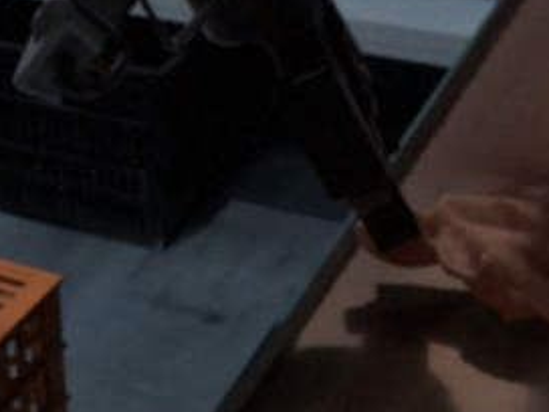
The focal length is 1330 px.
What's the camera depth reading for the point at (x=249, y=168)?

2.21 metres

What's the camera-distance offset of the point at (x=132, y=279) beyond the point at (x=463, y=263)?

1.22 metres

the depth at the point at (x=154, y=152)?

1.90 metres

Quick one: depth of the point at (x=17, y=384)?

1.39 metres

Please compute the straight-line distance between the point at (x=17, y=384) and the point at (x=463, y=263).

0.80 metres

How far off is the point at (x=67, y=338) from whoever took this picture?

1.79 metres

Along the viewing direction, how far away is the point at (x=212, y=394)?

1.69 metres

